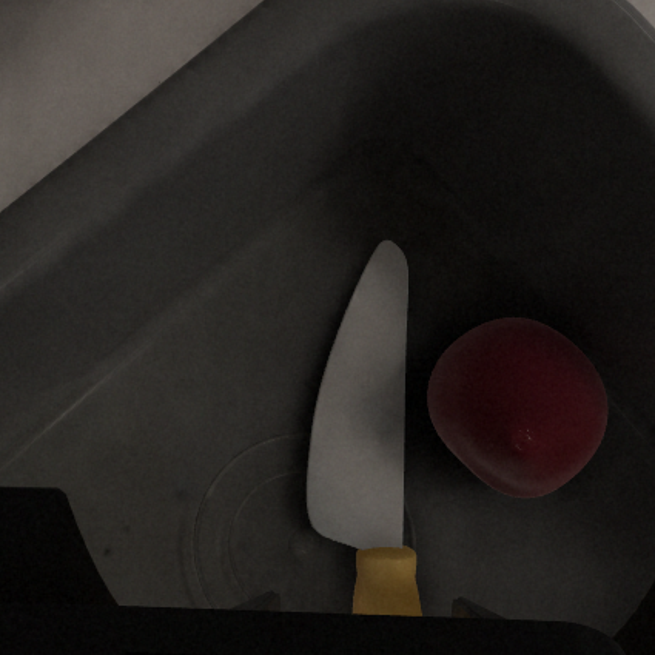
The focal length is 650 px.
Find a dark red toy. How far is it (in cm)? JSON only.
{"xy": [483, 401], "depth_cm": 13.2}
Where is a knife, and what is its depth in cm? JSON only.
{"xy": [366, 336], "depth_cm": 16.6}
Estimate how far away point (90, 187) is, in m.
0.105
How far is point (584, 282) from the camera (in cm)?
14.5
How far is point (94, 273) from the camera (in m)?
0.122
